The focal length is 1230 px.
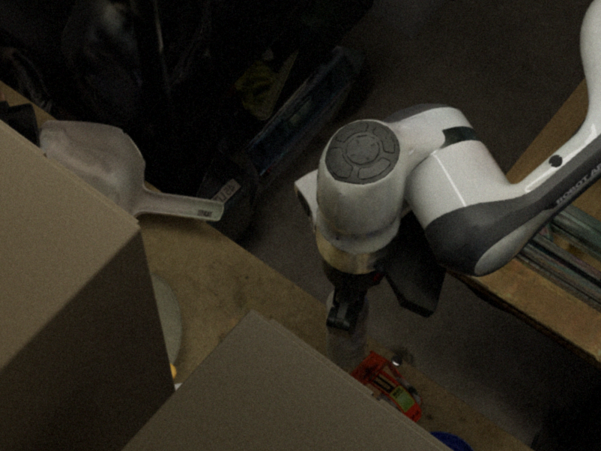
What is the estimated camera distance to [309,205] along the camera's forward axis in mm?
1306

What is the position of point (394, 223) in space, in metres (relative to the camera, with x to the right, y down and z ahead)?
(0.096, -0.002, 1.257)

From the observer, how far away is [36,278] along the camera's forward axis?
2.278ft

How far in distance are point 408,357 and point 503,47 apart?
34.89 inches

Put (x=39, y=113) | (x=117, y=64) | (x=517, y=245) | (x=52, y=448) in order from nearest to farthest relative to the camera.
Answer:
(x=52, y=448)
(x=517, y=245)
(x=39, y=113)
(x=117, y=64)

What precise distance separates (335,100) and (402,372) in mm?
1087

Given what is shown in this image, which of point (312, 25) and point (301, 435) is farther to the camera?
point (312, 25)

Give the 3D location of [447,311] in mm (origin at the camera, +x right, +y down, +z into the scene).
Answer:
(329, 191, 2758)

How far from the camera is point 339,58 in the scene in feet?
8.87

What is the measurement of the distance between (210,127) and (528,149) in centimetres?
74.8

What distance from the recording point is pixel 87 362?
758mm

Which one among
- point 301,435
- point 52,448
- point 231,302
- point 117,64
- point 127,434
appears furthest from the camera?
point 117,64

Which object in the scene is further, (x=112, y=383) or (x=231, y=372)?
(x=112, y=383)

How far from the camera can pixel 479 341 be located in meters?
2.72

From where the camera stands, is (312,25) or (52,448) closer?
(52,448)

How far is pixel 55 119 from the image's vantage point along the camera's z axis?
1.90m

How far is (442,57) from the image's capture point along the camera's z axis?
3.08 metres

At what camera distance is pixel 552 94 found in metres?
3.03

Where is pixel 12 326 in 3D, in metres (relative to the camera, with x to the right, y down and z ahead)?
(-0.160, 0.056, 0.679)

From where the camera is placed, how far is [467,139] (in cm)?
121.5

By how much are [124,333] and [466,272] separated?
50.1 centimetres

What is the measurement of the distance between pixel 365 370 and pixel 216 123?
1.03 m

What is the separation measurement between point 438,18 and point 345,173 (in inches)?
81.01
